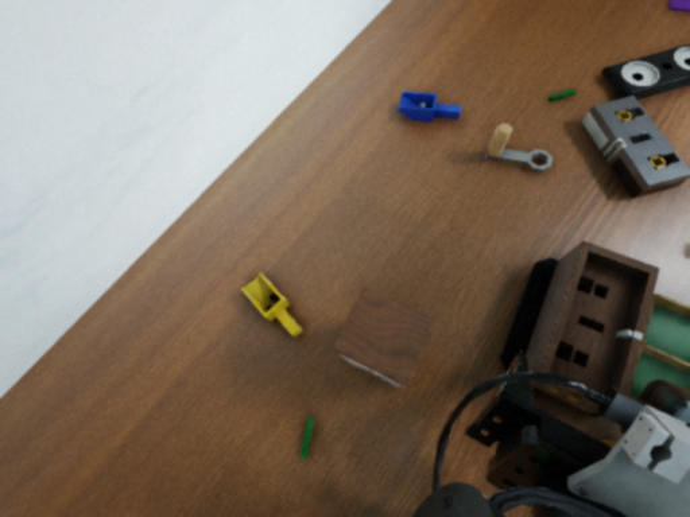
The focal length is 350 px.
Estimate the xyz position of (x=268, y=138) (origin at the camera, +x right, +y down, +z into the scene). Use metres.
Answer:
(-0.107, -0.169, 0.485)

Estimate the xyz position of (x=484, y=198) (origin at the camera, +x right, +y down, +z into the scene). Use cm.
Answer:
(16.7, -7.2, 41.4)

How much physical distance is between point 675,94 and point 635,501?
495mm

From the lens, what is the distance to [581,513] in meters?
0.164

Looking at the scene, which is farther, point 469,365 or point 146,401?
point 146,401

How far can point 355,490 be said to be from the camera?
32.1 centimetres

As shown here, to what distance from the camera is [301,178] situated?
0.454 meters

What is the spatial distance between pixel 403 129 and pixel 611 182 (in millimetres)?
253

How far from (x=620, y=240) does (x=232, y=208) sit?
0.454 m

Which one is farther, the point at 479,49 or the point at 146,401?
the point at 479,49

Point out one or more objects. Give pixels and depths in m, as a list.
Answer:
- yellow scoop (252,290): 0.390 m
- grey rectangular block (628,154): 0.383 m
- crank (493,147): 0.408 m
- blue scoop (410,104): 0.466 m
- black rectangular tray (656,80): 0.427 m

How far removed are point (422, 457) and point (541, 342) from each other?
15.3 centimetres

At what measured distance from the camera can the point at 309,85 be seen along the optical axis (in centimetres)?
51.2

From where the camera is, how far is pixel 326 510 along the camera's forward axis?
1.042 feet

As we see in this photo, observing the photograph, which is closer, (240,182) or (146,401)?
(146,401)

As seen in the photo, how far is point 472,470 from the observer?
316 mm

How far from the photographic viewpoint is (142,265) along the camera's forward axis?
43.3 centimetres

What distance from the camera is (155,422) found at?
0.363 m
